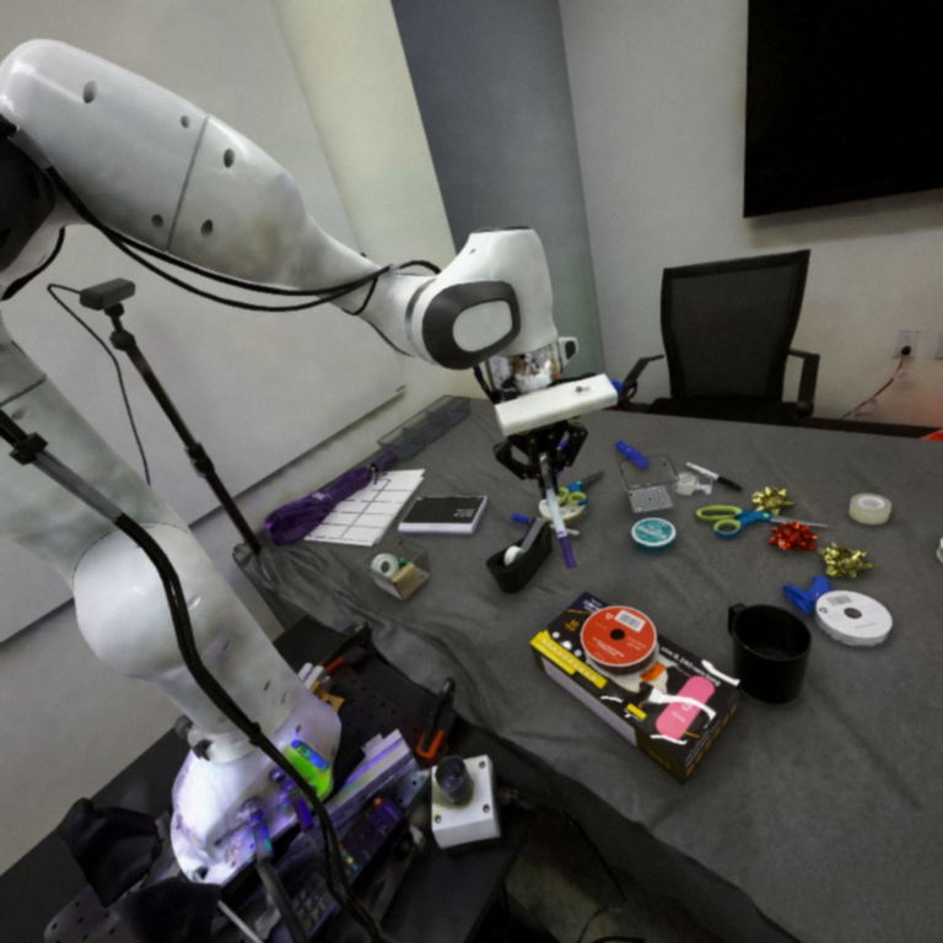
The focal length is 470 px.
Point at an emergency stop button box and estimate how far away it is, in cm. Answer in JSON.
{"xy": [473, 786], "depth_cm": 55.5}
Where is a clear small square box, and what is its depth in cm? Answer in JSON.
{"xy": [658, 472], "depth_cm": 100.7}
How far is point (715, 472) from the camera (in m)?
1.022
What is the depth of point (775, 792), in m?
0.530
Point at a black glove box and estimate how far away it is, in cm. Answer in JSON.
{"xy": [669, 729], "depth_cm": 56.1}
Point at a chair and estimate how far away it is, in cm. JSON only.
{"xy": [722, 365], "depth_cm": 176.7}
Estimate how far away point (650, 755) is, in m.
0.586
